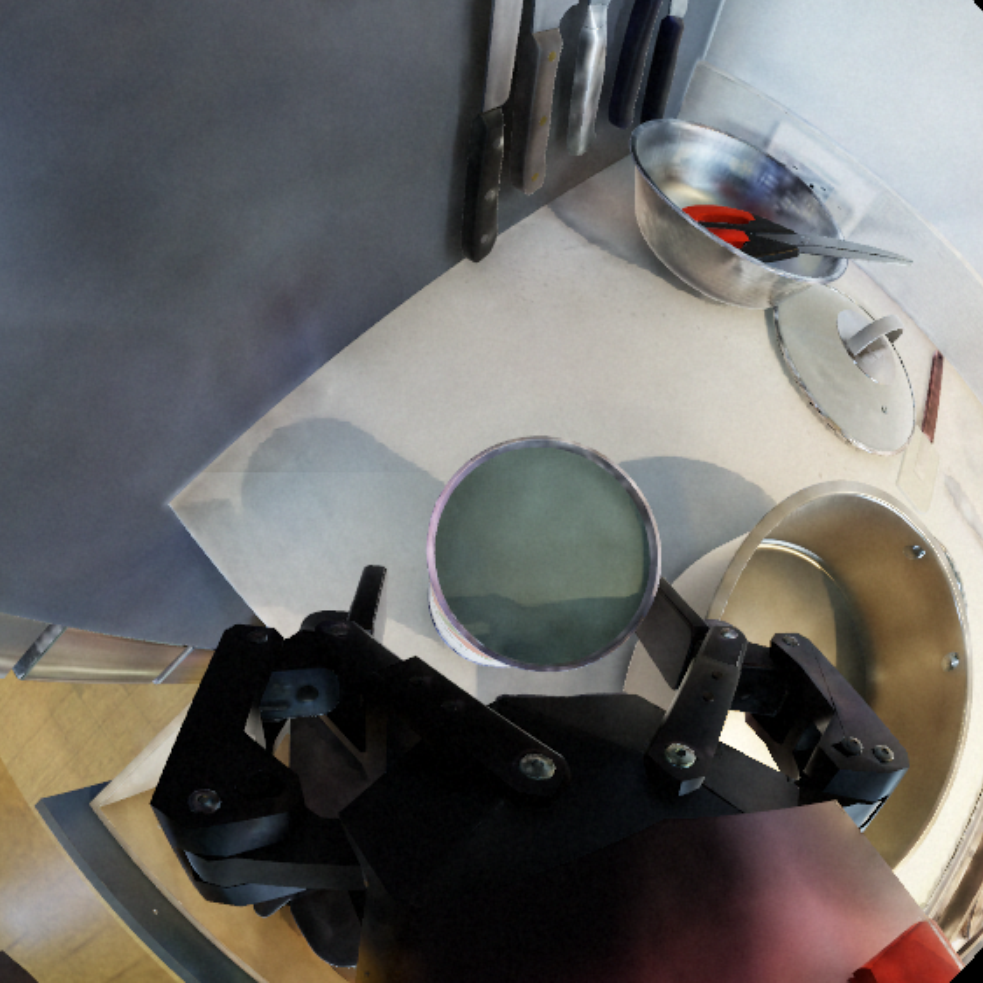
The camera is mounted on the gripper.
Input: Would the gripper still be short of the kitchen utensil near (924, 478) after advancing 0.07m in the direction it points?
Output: Yes
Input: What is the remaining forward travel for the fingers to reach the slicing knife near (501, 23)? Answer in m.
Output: About 0.049m
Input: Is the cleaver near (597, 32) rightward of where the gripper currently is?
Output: Yes
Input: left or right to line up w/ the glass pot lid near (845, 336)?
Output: Right
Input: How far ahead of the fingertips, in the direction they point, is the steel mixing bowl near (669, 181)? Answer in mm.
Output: About 260mm
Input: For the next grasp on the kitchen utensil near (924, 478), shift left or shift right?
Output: Right
